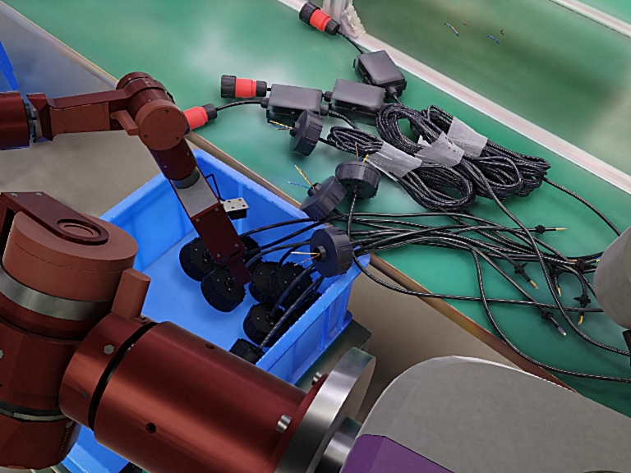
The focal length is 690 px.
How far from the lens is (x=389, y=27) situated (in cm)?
139.4

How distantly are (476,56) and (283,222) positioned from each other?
579 mm

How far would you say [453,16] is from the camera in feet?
4.716

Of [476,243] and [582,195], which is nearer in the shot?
[476,243]

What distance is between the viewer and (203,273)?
1.128 m

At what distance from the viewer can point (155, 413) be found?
1.391ft

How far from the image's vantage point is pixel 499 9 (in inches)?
57.87

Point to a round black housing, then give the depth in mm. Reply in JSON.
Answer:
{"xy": [337, 261], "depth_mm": 956}

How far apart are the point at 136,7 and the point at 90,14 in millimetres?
89

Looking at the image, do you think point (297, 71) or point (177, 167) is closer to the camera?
point (177, 167)

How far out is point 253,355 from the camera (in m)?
1.008

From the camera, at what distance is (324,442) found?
0.385 m

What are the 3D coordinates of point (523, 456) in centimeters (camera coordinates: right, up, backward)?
(10.8, -11.4, -35.7)

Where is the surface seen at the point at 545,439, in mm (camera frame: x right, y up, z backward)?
(121, -107, -364)

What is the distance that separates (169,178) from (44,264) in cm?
45.1

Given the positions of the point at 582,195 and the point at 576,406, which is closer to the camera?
the point at 576,406

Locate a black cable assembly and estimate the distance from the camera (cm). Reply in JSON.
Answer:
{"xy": [297, 100], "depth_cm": 116.3}

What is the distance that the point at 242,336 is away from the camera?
1.107 meters

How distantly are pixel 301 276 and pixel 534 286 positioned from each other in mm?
341
